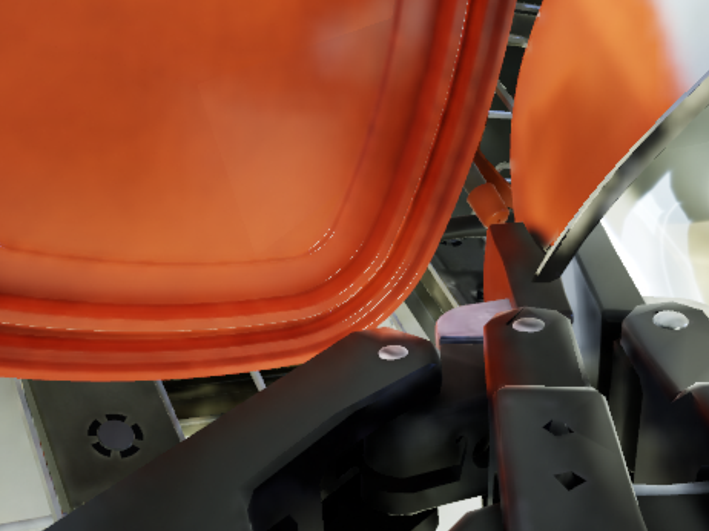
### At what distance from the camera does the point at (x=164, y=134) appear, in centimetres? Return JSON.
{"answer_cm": 26.4}

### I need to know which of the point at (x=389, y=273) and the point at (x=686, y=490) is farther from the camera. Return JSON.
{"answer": "point at (x=389, y=273)"}

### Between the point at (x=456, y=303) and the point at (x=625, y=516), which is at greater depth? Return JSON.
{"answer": "point at (x=456, y=303)"}

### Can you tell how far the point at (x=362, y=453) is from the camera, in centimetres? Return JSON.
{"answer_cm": 13.2}

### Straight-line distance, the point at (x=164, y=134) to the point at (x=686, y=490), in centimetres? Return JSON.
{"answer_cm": 19.6}

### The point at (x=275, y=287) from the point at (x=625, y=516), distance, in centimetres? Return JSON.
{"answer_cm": 22.7}

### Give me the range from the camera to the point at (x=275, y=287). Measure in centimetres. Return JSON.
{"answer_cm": 30.4}

